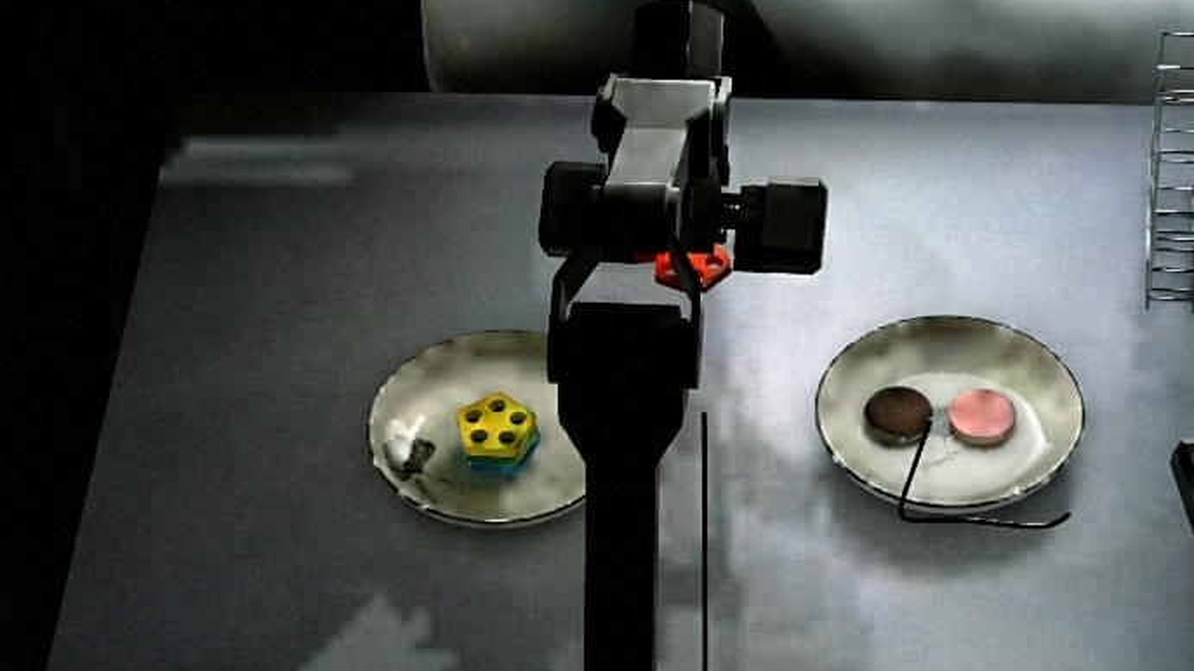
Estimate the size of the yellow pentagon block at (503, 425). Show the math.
Physical span ≈ 5.3 cm
Opposite edges: (457, 425), (536, 425)
Apparent span = 536 - 457 = 79 px
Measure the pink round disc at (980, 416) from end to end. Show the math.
Physical span ≈ 4.5 cm
Opposite edges: (949, 416), (1016, 416)
Apparent span = 1016 - 949 = 67 px
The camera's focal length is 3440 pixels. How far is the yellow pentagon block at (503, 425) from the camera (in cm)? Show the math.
Distance = focal length × physical span / apparent span = 3440 × 5.3 / 79 = 230.8 cm
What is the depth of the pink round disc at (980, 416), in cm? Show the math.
Distance = focal length × physical span / apparent span = 3440 × 4.5 / 67 = 231.0 cm
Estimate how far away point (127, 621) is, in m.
2.238
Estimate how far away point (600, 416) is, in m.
1.888
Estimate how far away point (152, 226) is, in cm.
249.8
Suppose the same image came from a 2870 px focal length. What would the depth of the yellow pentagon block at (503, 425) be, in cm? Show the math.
Distance = focal length × physical span / apparent span = 2870 × 5.3 / 79 = 192.5 cm
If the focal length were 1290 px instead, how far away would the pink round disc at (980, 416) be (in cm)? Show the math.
Distance = focal length × physical span / apparent span = 1290 × 4.5 / 67 = 86.6 cm
